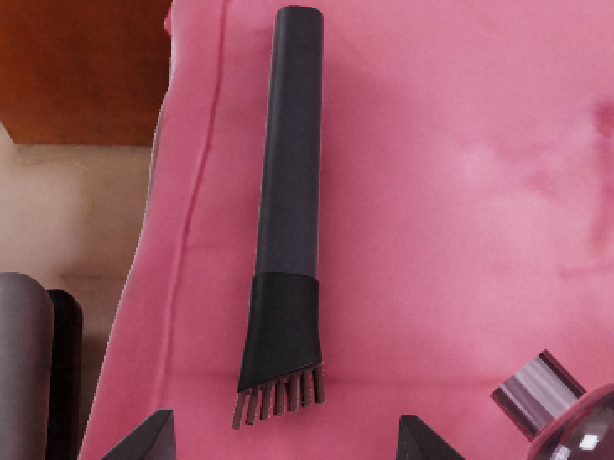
Q: How far must you still advance to be level with the spot at (x=267, y=308), in meters?
A: It's 0.073 metres.
Q: What lateral correction lines the TCP up with the spot at (x=267, y=308), in meters?
A: 0.006 metres to the left to line up with the spot at (x=267, y=308).
